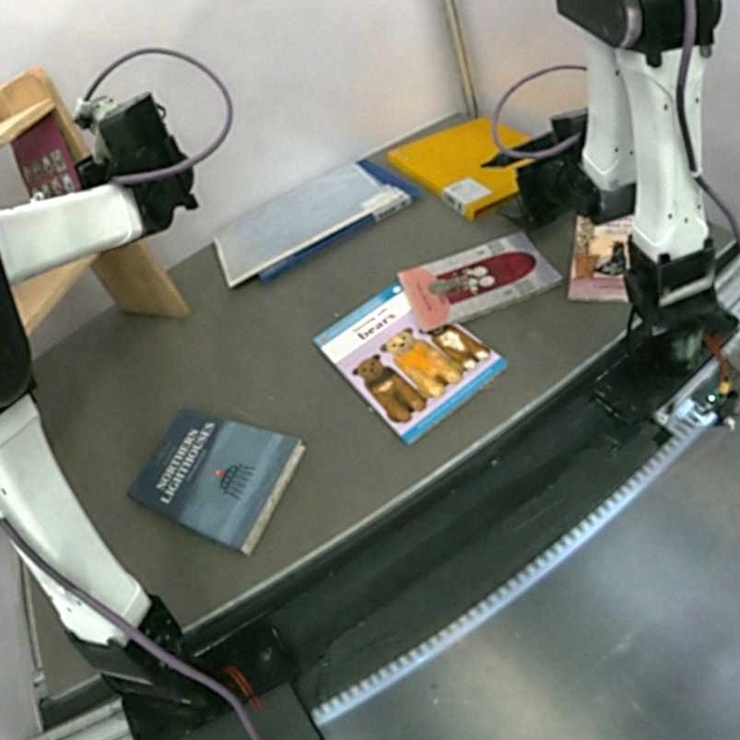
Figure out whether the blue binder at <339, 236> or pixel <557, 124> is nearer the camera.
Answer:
Pixel <557, 124>
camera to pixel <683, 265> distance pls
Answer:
43.0 cm
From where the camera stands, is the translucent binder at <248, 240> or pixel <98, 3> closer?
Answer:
Pixel <98, 3>
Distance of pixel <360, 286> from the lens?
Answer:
79.7 cm
